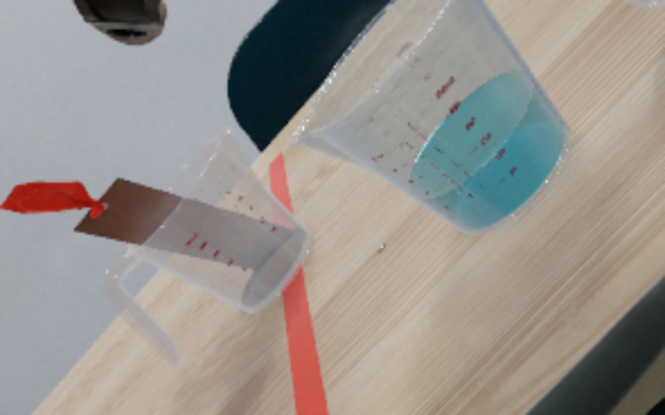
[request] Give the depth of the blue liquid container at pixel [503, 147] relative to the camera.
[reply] 31.3 cm.
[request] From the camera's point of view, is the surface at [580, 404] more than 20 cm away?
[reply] No.
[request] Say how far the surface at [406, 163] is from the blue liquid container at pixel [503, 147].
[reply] 4.0 cm.
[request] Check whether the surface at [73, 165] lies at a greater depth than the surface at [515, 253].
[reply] Yes.
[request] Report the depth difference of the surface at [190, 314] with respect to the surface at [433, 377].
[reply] 33.5 cm.
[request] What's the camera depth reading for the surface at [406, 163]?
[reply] 31.6 cm.
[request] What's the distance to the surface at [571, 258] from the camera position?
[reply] 28.1 cm.
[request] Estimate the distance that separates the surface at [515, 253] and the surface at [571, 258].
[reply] 3.5 cm.
